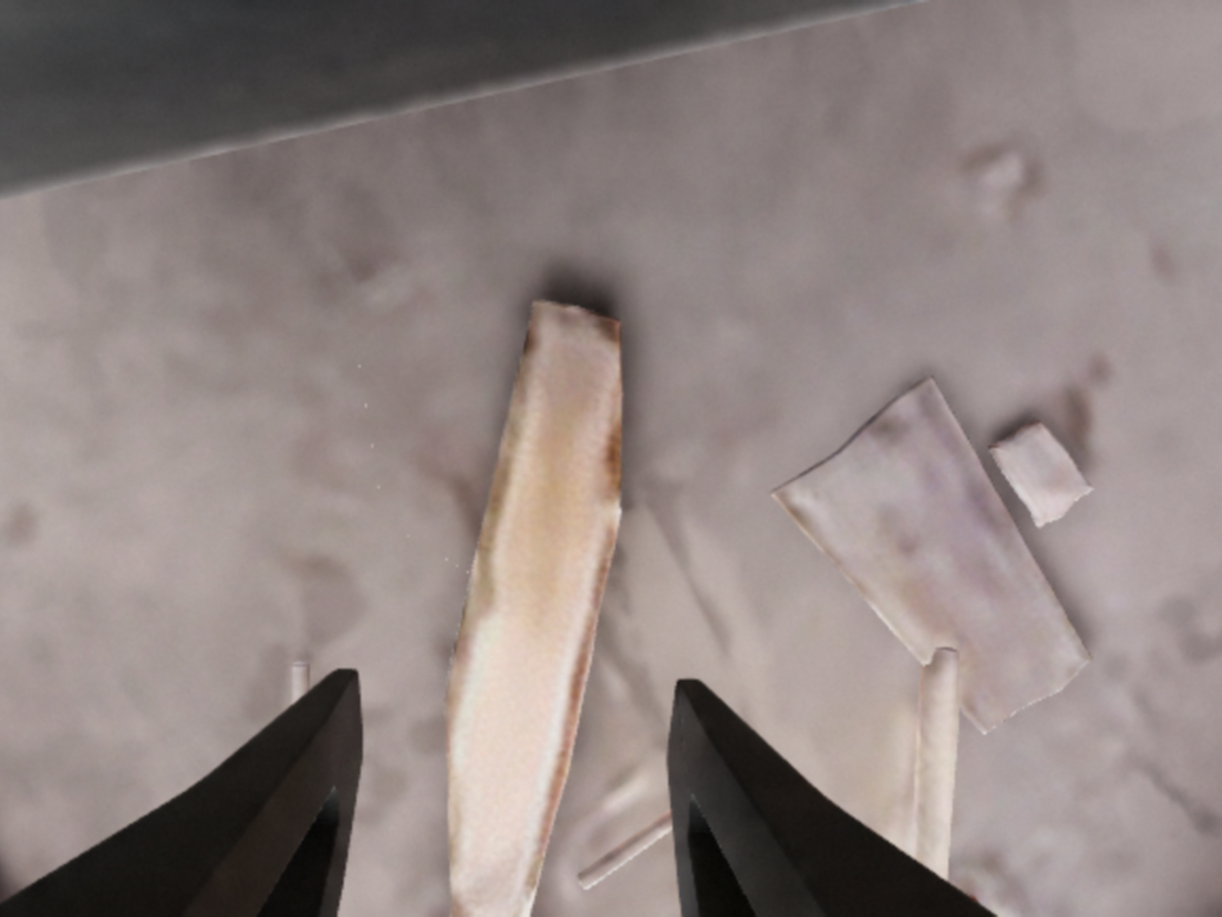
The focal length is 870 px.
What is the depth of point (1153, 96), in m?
0.15
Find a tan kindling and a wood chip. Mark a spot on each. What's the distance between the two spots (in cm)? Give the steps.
Tan kindling: at (567, 357), depth ≈ 14.7 cm
Wood chip: at (1010, 625), depth ≈ 15.3 cm
Difference across the image ≈ 9.1 cm
Depth difference = 15.3 - 14.7 = 0.6 cm
Straight-line distance = √(difference across the image² + depth difference²) = √(9.1² + 0.6²) = 9.1 cm
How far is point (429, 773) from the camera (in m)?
0.15
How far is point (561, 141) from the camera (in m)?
0.15
